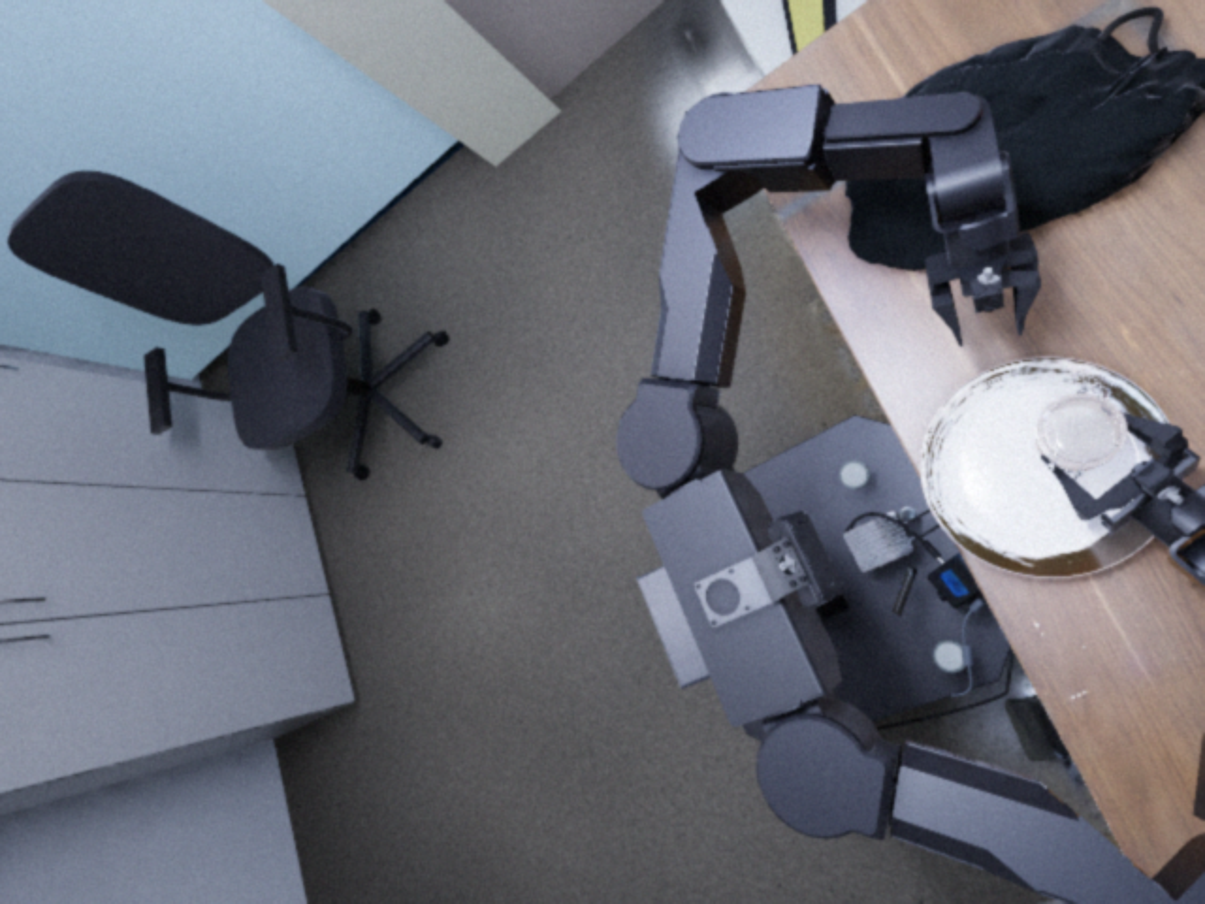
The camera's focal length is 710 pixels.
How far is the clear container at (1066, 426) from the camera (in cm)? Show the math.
True size ~ 7.9 cm
Edges: (1061, 397), (1099, 466)
Size in the image = sqrt((1099 - 1061)**2 + (466 - 397)**2) = 79 px
Distance from the camera = focal length * true size / size in the image = 710 * 7.9 / 79 = 71.0 cm
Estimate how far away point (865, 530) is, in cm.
142.0
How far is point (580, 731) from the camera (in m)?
2.109
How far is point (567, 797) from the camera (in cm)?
210.9
